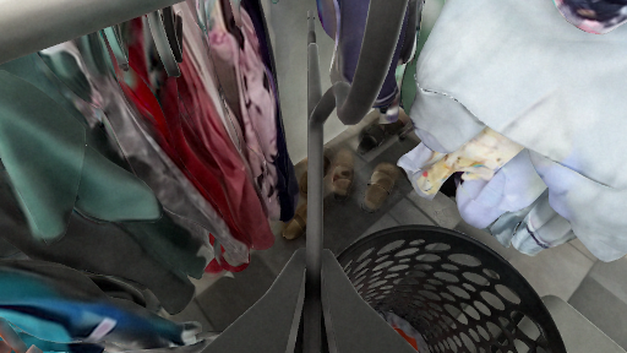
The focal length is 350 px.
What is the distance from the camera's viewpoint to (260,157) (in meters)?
0.612

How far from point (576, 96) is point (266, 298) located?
0.457m

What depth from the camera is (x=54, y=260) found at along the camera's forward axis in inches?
13.09

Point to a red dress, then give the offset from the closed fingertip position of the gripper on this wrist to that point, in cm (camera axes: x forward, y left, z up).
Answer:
[210,174], offset (36.9, 14.5, 3.1)

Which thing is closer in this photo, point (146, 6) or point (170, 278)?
point (146, 6)

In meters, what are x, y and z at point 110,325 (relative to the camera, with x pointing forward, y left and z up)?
(0.343, 0.201, -0.148)

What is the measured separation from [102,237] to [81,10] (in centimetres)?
37.7

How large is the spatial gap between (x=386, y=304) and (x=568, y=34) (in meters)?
0.840

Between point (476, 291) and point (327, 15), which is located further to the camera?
point (476, 291)

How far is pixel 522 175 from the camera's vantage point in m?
0.570

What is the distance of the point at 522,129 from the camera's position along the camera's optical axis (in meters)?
0.429

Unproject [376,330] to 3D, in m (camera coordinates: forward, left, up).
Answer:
(0.064, -0.012, -0.028)

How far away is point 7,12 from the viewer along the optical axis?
0.078 metres

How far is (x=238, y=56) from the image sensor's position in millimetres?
446

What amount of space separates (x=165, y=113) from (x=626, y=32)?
479 mm

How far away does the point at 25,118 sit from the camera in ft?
0.850

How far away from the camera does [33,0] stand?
79mm

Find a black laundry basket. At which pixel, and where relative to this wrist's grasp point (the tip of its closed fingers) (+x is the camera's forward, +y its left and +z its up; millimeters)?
(540,314), offset (476, -389, -207)

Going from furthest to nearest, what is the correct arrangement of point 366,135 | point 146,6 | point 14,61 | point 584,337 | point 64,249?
point 366,135
point 584,337
point 64,249
point 14,61
point 146,6

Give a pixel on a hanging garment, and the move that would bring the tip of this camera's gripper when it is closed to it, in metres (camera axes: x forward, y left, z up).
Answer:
(252, 72), offset (0.353, 0.082, 0.169)
